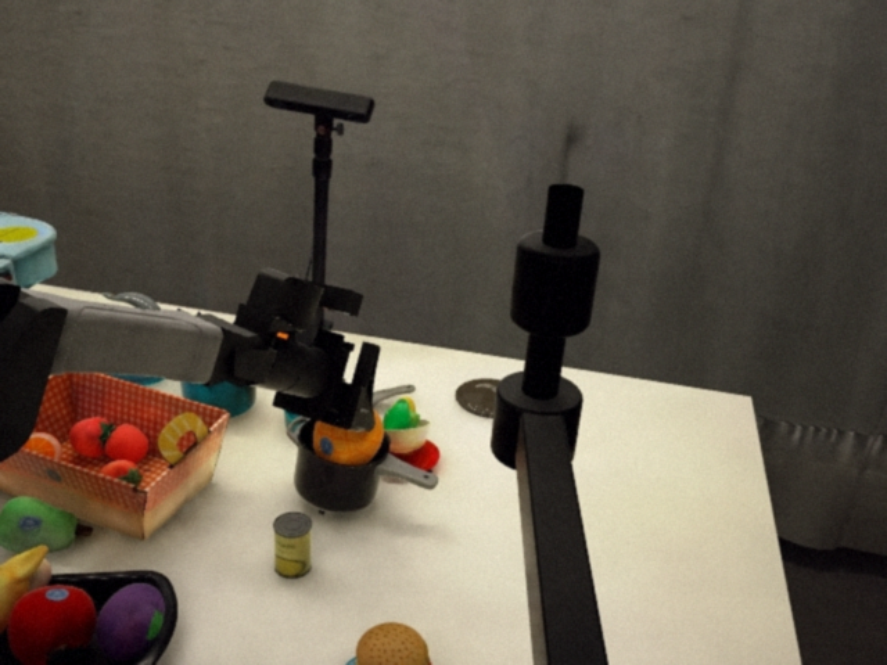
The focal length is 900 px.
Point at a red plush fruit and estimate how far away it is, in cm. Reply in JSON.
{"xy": [126, 441], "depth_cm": 114.7}
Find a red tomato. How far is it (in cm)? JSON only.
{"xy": [83, 442], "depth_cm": 114.9}
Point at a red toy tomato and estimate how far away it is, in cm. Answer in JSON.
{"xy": [54, 628], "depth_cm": 85.1}
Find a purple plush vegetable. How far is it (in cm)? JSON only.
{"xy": [125, 640], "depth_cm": 86.0}
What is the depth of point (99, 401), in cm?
120.1
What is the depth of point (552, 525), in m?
0.310
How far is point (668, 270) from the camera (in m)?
1.946
